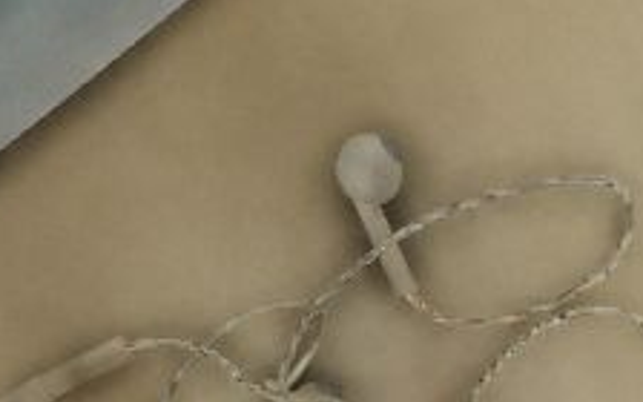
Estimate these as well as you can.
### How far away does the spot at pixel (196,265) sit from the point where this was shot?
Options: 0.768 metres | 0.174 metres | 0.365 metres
0.174 metres

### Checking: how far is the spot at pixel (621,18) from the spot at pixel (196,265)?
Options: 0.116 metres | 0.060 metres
0.116 metres

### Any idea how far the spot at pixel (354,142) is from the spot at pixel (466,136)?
0.029 metres

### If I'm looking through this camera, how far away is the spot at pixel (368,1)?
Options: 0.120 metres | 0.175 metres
0.175 metres

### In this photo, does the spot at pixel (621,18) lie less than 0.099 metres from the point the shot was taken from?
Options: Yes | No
No

